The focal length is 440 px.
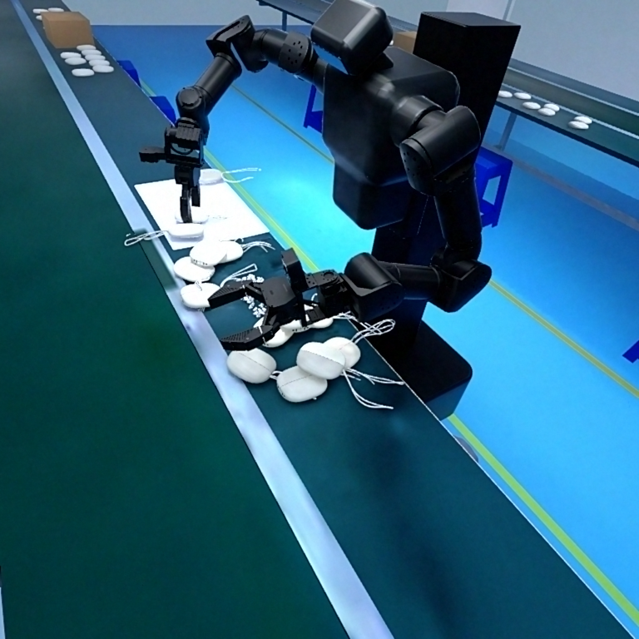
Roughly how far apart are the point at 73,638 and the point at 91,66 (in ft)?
9.005

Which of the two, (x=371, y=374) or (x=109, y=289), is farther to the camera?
(x=109, y=289)

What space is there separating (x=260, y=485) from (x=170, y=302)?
534mm

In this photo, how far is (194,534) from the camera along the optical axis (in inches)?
27.70

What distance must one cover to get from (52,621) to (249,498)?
1.005 feet

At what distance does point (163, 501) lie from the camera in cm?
73.7

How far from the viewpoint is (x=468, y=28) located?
90.2cm

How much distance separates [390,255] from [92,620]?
1.075m

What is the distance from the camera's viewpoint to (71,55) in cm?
247.3

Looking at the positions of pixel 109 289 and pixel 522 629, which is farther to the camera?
pixel 109 289

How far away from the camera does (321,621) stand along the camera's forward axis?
634 millimetres

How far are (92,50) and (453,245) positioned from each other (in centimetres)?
266.5

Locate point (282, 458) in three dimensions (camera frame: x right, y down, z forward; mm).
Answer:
(-68, 255, 815)

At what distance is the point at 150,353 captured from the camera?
0.970m

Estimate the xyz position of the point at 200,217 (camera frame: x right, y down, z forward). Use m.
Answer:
(-0.365, -0.312, 1.355)

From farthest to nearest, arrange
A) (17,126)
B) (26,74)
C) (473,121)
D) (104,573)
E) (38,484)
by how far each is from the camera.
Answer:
(26,74), (17,126), (473,121), (38,484), (104,573)

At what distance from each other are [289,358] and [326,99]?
0.594 meters

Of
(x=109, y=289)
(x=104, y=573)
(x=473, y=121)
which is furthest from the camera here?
(x=109, y=289)

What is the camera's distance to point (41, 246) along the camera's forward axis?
3.969 ft

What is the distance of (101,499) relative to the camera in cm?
72.9

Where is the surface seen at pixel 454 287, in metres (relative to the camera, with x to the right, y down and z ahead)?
(0.292, -0.069, 0.956)

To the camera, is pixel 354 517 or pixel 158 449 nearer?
pixel 354 517

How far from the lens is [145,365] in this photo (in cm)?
94.3
